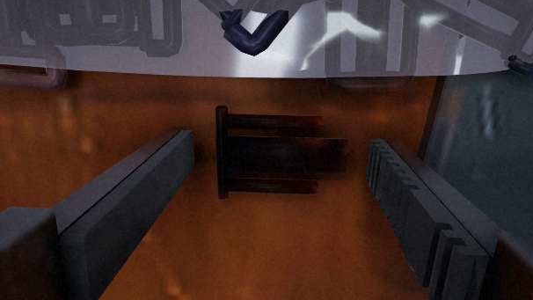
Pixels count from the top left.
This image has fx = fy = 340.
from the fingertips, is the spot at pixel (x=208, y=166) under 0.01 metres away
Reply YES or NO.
NO
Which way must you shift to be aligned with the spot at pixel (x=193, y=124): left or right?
Left
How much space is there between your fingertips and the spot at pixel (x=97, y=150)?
0.057 metres
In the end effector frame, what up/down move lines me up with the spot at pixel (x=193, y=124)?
Up: 0.007 metres
